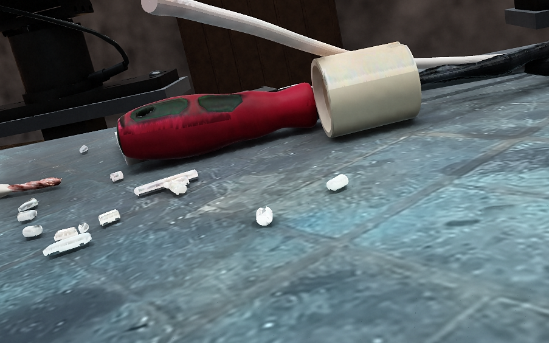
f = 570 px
The cream lamp socket near x=355, y=79 is how far from the camera?
a: 778 mm b: 233 mm c: 1420 mm d: 426 mm
Answer:
b
Is the white insulation scrap near x=79, y=238 less than 400 mm away from where the picture was taken?
a: Yes b: No
Answer:
a
I want to know how far the white insulation scrap near x=79, y=238 is from the long white cable near x=180, y=6.
a: 48 mm b: 80 mm c: 222 mm d: 134 mm
Answer:
b
Which is closest to the camera between the small white plastic scrap near x=193, y=174 and the long white cable near x=180, y=6?
a: the small white plastic scrap b: the long white cable
Answer:
b
The surface at x=219, y=125 vs the surface at x=44, y=46, which is nearer the lens?
a: the surface at x=219, y=125 b: the surface at x=44, y=46
Answer:
a
the surface at x=498, y=257 further from lens than the surface at x=112, y=137
a: No b: Yes
Answer:
a
